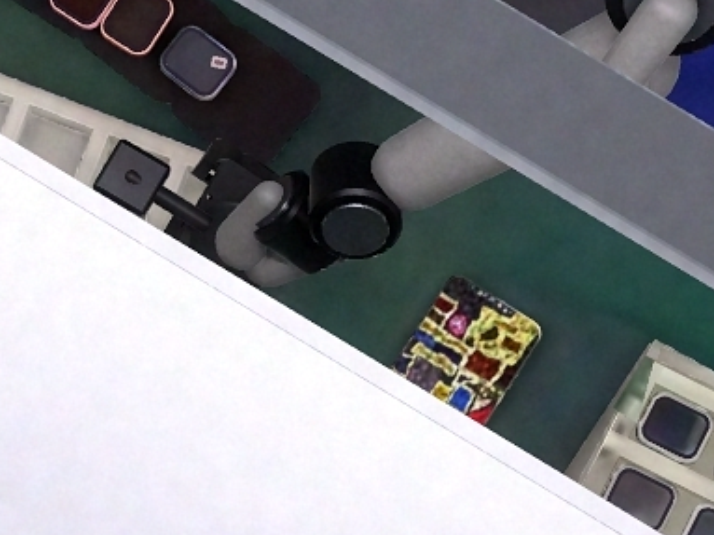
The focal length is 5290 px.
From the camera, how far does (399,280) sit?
12.784 feet

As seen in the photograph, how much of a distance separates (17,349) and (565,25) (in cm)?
136.9

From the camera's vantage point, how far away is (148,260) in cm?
341.6

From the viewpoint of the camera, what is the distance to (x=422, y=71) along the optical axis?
280.2 cm

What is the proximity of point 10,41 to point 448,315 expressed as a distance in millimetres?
382

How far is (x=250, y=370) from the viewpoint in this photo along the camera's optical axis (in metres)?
3.410

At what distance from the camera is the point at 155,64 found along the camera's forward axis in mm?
3907

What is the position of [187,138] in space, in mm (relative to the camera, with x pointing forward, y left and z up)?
(3904, 125, 95)

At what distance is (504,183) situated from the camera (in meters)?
3.908

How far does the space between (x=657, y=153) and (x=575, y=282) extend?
1.103 m

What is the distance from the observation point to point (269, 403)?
340.8 cm

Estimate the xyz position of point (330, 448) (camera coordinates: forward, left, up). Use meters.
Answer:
(3.406, 0.017, -0.116)

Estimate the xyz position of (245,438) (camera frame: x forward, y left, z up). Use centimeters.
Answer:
(340.4, 7.2, -11.0)

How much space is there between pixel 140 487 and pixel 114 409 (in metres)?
0.053

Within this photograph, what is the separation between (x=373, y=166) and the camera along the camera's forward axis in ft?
11.781

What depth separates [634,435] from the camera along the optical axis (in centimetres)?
380.1
